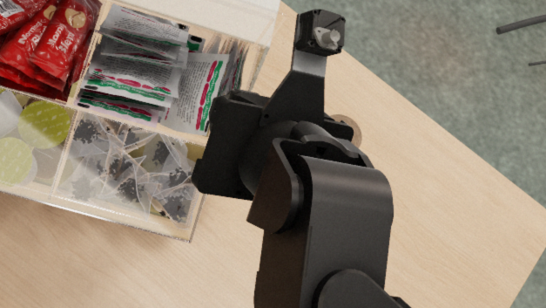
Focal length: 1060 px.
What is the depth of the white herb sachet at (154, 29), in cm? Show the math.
Physical size ~ 6.9 cm
Edge pixels: (107, 15), (187, 39)
Size in the image = sqrt((187 - 107)**2 + (39 - 15)**2) = 84 px
Depth = focal length * physical size / size in the image = 1060 * 6.9 / 84 = 87.1 cm
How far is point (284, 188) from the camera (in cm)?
62.6
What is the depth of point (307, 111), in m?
0.712
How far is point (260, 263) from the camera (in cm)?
65.2
